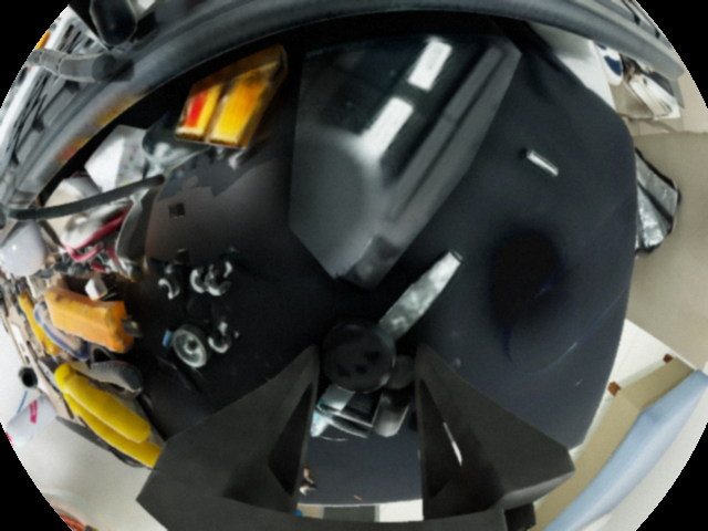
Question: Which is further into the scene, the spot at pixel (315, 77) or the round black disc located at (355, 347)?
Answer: The round black disc located at (355, 347)

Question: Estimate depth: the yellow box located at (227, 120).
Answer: 82 mm

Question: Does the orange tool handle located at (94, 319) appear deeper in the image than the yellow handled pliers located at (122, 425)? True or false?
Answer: False

